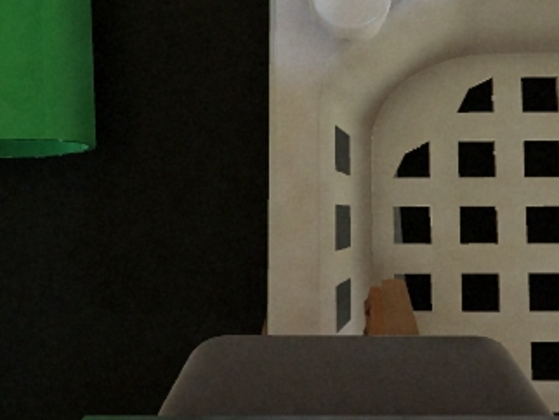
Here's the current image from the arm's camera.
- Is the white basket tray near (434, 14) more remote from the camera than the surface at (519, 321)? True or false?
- false
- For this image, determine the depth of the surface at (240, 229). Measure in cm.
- 14.5 cm
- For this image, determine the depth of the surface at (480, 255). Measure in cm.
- 13.8 cm
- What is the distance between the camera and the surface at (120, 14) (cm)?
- 14.8 cm
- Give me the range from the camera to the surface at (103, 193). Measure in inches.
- 5.8 in
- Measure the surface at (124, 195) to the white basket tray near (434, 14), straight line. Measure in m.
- 0.076 m
